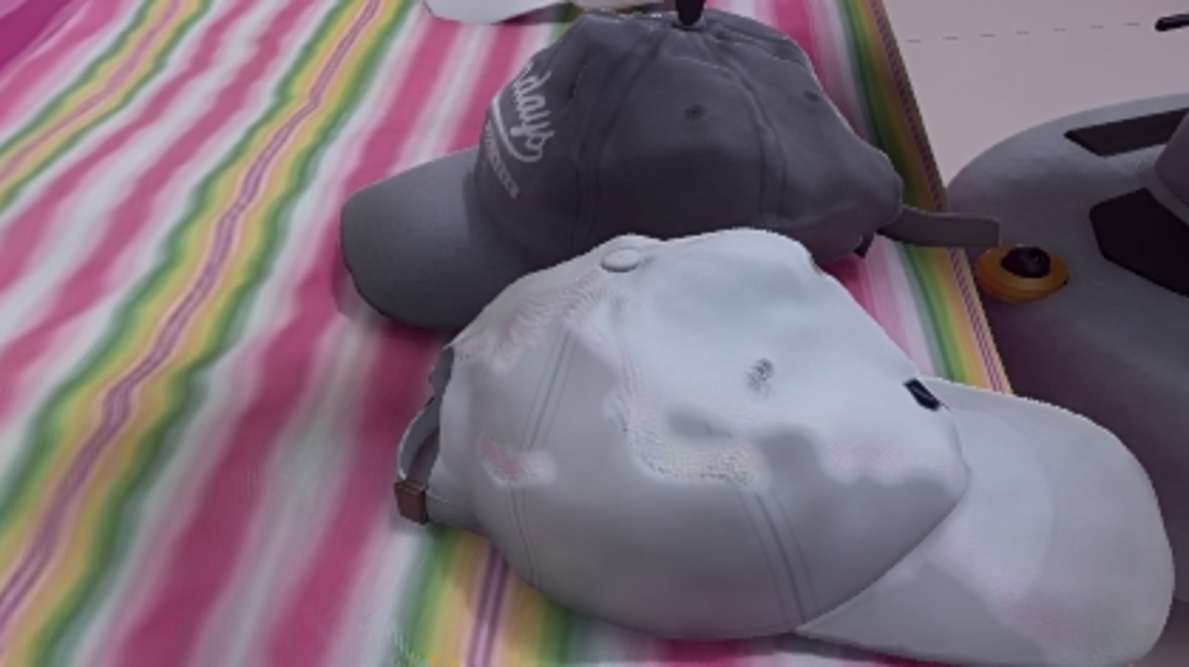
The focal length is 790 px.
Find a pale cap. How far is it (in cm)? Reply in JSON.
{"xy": [679, 367], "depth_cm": 24.9}
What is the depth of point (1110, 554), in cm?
27.2
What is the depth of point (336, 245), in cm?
47.8
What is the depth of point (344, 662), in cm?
29.7
